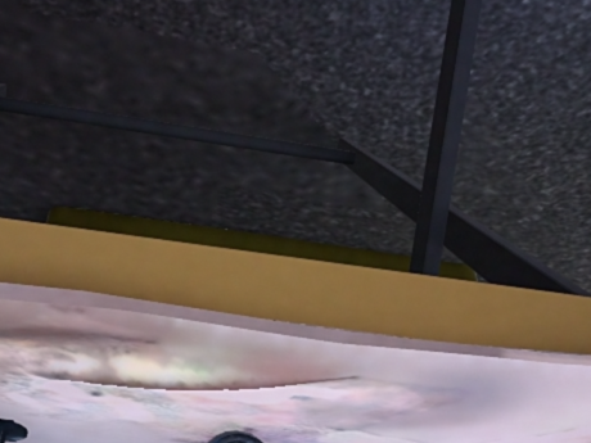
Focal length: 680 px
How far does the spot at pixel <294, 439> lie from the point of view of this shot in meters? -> 0.15
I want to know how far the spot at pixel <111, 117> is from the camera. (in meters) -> 0.73
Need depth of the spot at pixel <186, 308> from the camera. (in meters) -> 0.11
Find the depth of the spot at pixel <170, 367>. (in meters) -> 0.12
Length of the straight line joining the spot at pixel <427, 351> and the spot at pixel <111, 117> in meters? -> 0.67
